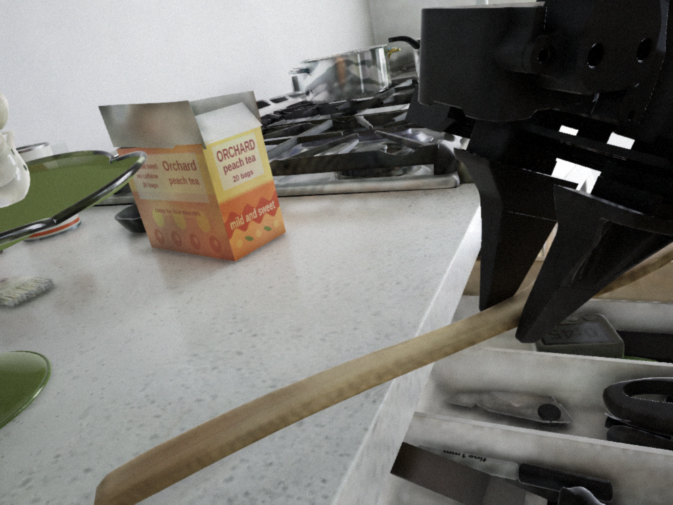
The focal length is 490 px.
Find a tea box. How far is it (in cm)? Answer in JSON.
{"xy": [196, 144], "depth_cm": 40.2}
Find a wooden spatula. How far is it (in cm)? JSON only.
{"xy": [359, 375], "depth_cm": 19.3}
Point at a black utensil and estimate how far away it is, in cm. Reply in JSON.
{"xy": [617, 401], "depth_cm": 35.8}
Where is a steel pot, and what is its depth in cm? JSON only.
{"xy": [356, 65], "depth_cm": 104.8}
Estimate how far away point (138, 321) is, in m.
0.367
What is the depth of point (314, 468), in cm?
20.7
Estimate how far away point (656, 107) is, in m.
0.169
